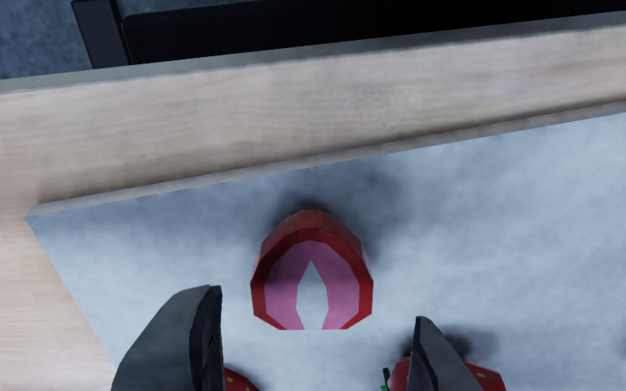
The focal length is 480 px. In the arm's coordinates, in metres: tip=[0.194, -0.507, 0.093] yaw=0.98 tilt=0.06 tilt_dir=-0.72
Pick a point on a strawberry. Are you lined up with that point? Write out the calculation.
Strawberry: pixel (293, 265)
Going straight down, the gripper lands at: (319, 303)
Offset right in the picture: about -0.008 m
Offset up in the picture: about 0.017 m
Picture right, in the arm's axes = (cos(yaw), sin(yaw)) = (cos(0.98), sin(0.98)) = (0.557, 0.830)
Picture up, in the arm's axes = (-sin(yaw), cos(yaw)) = (-0.830, 0.557)
Move = offset right * picture right + offset up * picture up = -0.008 * (0.557, 0.830) + 0.017 * (-0.830, 0.557) = (-0.019, 0.003) m
New position = tip + move = (0.194, -0.507) + (-0.019, 0.003) = (0.175, -0.504) m
Distance to move = sqrt((-0.019)^2 + 0.003^2) = 0.019 m
Lined up (within 0.02 m)? 0.019 < 0.02, so yes
